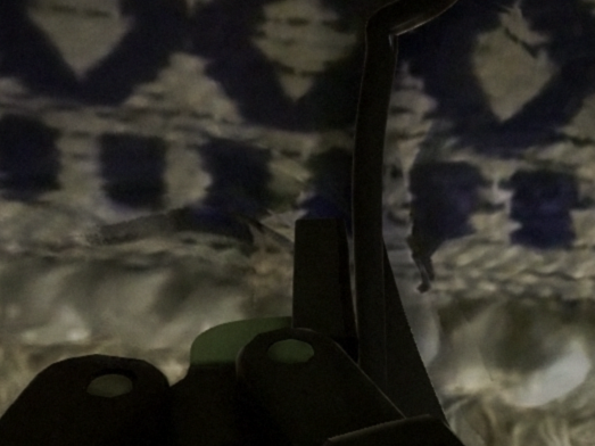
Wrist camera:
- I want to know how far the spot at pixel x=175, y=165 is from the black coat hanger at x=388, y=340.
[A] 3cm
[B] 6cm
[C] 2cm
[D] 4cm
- B
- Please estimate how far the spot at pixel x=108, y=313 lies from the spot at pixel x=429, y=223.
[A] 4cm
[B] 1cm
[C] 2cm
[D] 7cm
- D
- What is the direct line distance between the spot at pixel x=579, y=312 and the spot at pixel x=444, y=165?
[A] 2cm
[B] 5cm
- B
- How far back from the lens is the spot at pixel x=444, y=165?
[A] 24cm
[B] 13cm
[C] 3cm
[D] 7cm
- A
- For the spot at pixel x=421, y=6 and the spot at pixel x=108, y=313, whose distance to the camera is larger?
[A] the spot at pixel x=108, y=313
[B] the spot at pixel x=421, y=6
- A
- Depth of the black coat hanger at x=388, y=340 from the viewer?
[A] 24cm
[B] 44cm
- A
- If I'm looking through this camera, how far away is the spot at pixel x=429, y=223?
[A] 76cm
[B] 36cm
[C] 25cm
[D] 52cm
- C
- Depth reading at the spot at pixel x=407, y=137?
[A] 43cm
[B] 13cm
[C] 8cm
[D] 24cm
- D
